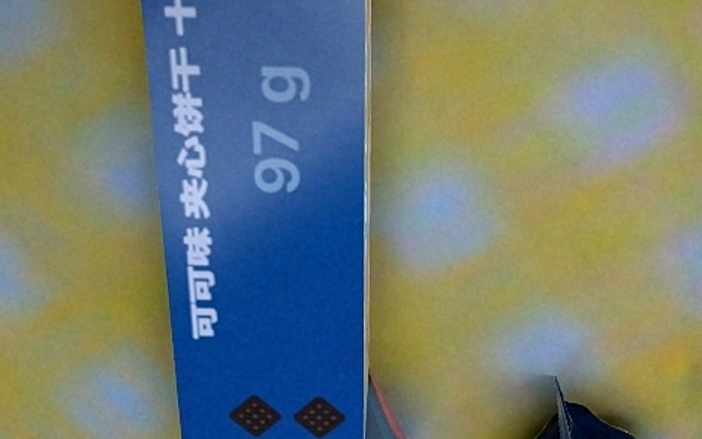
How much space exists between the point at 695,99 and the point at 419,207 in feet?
0.252

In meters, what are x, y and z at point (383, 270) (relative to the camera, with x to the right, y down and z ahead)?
(0.009, 0.014, 0.331)

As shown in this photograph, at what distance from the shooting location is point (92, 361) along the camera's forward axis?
13.79 inches

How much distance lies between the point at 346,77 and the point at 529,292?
0.349 ft

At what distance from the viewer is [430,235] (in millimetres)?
325

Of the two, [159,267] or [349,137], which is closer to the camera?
[349,137]

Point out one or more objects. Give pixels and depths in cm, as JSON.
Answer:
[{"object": "blue cookie box", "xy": [298, 171], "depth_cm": 26.5}]

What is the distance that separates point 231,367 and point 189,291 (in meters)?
0.023

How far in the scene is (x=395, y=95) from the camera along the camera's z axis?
30.6 centimetres

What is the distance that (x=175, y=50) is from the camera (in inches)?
9.95

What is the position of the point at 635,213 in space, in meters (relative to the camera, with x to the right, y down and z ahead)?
(0.076, -0.002, 0.319)

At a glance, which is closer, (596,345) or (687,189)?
(687,189)

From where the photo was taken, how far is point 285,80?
0.255m

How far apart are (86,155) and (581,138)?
13.0cm

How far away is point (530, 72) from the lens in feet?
0.987

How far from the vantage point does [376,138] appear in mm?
312

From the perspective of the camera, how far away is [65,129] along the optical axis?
315 millimetres

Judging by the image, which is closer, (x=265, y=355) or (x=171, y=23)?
(x=171, y=23)
